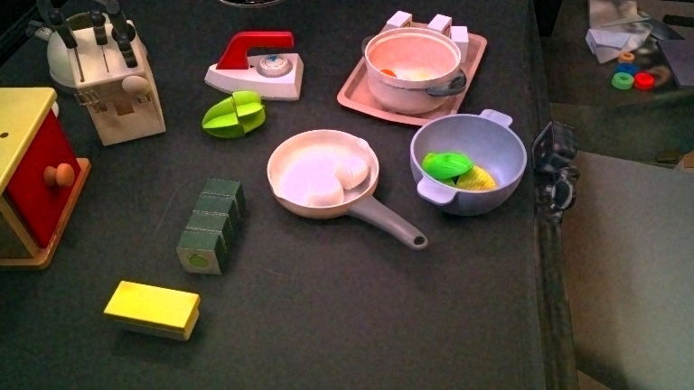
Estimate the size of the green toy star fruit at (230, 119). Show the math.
Physical size ≈ 7.3 cm
Opposite edges: (210, 133), (260, 99)
Size in pixels = √((260 - 210)² + (133 - 99)²) = 60 px
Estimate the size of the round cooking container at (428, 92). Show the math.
Physical size ≈ 11.5 cm
Opposite edges: (367, 78), (460, 60)
Size in pixels = √((460 - 367)² + (78 - 60)²) = 95 px
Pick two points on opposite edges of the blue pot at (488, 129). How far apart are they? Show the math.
Physical size ≈ 11.9 cm
Opposite edges: (412, 172), (526, 155)
Size in pixels = √((526 - 412)² + (172 - 155)²) = 115 px
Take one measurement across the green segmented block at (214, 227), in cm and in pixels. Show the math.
Physical size ≈ 5.0 cm
Opposite edges: (191, 214), (233, 239)
Size in pixels = √((233 - 191)² + (239 - 214)²) = 49 px
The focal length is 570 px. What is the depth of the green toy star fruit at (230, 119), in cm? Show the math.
Depth = focal length × physical size / size in pixels = 570 × 7.3 / 60 = 69.3 cm
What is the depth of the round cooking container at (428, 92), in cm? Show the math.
Depth = focal length × physical size / size in pixels = 570 × 11.5 / 95 = 69.0 cm
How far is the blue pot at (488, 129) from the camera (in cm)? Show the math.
Depth = focal length × physical size / size in pixels = 570 × 11.9 / 115 = 59.0 cm
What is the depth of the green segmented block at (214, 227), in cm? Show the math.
Depth = focal length × physical size / size in pixels = 570 × 5.0 / 49 = 58.2 cm
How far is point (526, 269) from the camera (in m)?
0.546
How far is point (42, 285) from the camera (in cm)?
54.1
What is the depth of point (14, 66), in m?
0.791
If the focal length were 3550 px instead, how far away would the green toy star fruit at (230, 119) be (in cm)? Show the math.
Depth = focal length × physical size / size in pixels = 3550 × 7.3 / 60 = 431.9 cm
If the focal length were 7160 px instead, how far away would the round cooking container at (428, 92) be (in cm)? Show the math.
Depth = focal length × physical size / size in pixels = 7160 × 11.5 / 95 = 866.7 cm
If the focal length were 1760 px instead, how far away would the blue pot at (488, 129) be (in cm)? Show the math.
Depth = focal length × physical size / size in pixels = 1760 × 11.9 / 115 = 182.1 cm
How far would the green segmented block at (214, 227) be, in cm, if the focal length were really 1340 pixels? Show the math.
Depth = focal length × physical size / size in pixels = 1340 × 5.0 / 49 = 136.7 cm
